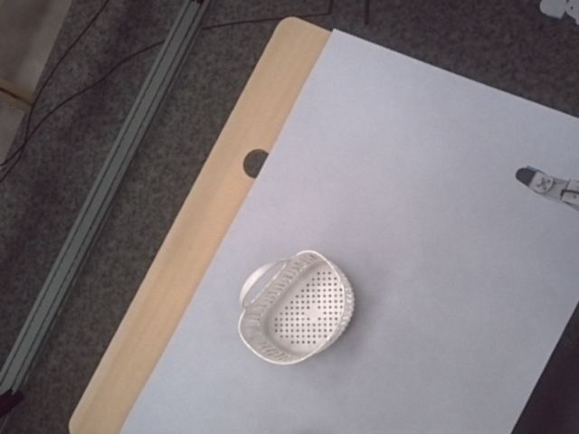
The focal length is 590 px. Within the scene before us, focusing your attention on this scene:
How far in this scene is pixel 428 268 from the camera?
851 mm

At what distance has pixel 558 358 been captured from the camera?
1056 mm

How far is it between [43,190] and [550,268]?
1.58 m

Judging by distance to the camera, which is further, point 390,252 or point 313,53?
point 313,53

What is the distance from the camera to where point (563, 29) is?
151.8 cm

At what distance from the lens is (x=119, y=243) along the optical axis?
1777 mm

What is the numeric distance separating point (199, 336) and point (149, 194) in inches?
36.43

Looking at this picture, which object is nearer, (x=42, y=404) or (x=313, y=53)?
(x=313, y=53)

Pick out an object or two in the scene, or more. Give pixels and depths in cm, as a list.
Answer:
- white plastic basket [300, 279]: 89.6 cm

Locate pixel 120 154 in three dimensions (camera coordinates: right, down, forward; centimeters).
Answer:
(-51.0, -19.0, 178.1)

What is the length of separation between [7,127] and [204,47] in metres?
0.73

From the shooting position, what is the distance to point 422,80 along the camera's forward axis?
900mm

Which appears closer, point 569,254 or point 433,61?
point 569,254

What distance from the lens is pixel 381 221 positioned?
0.88 m

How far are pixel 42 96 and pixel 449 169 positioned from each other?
1548 mm

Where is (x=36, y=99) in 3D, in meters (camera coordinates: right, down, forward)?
(-0.835, -0.387, 1.944)

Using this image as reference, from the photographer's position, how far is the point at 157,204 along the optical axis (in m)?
1.76

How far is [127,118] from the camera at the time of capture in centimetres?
179.6
